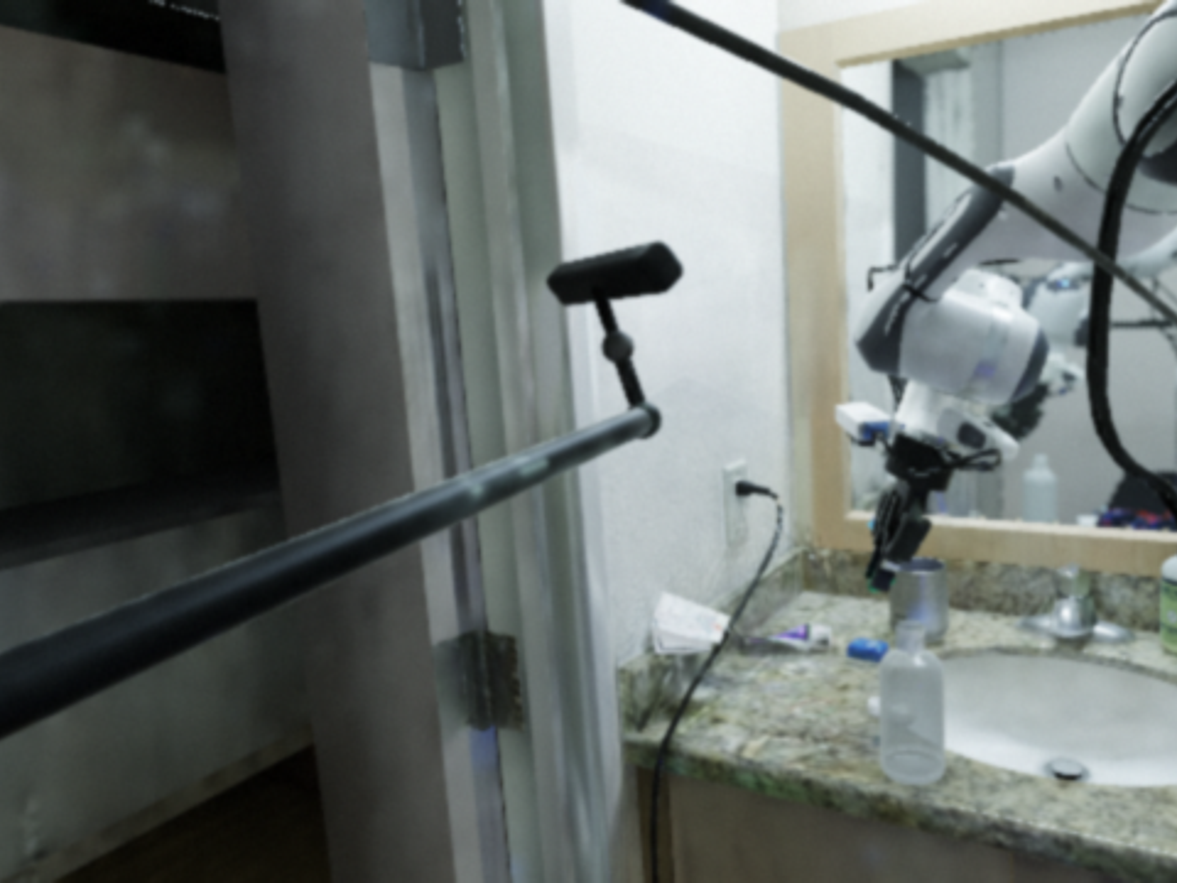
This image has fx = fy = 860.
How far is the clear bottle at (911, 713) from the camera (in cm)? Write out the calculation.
True size ≈ 13.5 cm
Opposite edges: (910, 652), (913, 784)
Size in the image = sqrt((913 - 910)^2 + (784 - 652)^2) = 132 px
Depth = focal length * true size / size in the image = 860 * 13.5 / 132 = 88.0 cm
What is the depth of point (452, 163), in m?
0.94
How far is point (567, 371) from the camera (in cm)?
91.1
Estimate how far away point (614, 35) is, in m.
0.98
